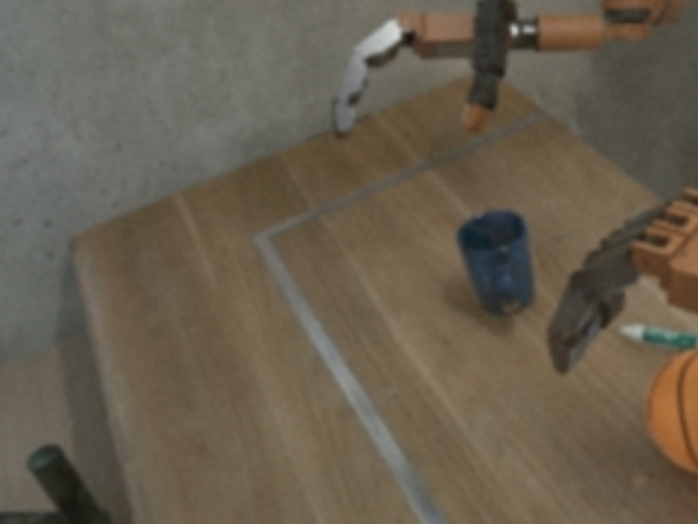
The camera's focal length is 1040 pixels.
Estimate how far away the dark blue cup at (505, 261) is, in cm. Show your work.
Real size ≈ 7.8 cm
Endpoints: (465, 271), (531, 255)
Size in the image = √((531 − 465)² + (271 − 255)²) = 68 px
Distance from the camera = focal length × real size ÷ size in the image = 1040 × 7.8 ÷ 68 = 119.3 cm
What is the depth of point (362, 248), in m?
1.42
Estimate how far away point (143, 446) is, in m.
1.17
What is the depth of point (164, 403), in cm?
122.6
